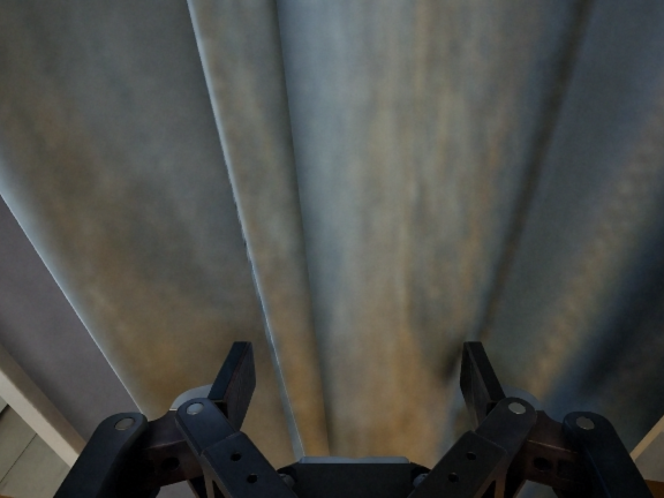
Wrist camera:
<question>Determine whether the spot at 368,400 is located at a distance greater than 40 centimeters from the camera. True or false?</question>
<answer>False.</answer>
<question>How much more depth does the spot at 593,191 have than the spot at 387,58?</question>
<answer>8.4 centimeters.</answer>
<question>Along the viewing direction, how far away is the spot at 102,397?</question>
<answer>48.9 centimeters.</answer>
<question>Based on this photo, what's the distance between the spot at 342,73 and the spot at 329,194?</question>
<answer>3.0 centimeters.</answer>
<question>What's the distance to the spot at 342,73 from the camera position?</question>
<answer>8.9 centimeters.</answer>
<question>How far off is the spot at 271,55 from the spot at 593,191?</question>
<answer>13.9 centimeters.</answer>
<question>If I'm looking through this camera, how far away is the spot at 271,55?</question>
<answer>9.3 centimeters.</answer>
